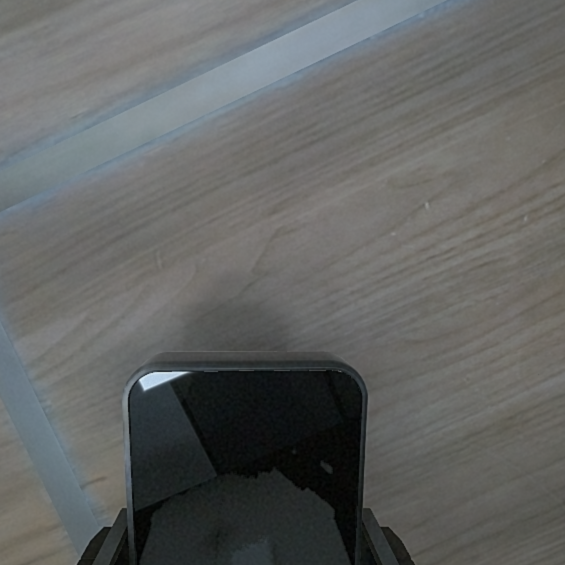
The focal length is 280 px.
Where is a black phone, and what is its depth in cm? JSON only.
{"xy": [265, 472], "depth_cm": 9.0}
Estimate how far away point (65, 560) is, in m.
0.16
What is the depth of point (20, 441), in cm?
15.2
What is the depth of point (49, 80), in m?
0.14
